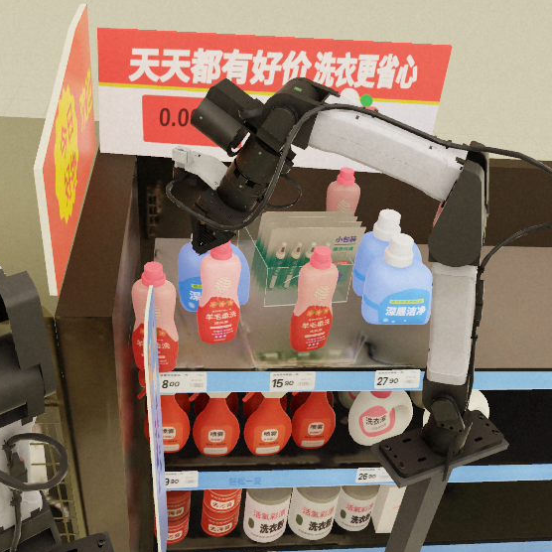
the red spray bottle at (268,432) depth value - 129.2 centimetres
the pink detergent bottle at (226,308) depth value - 115.5 centimetres
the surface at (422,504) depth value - 107.7 centimetres
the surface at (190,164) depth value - 92.0 centimetres
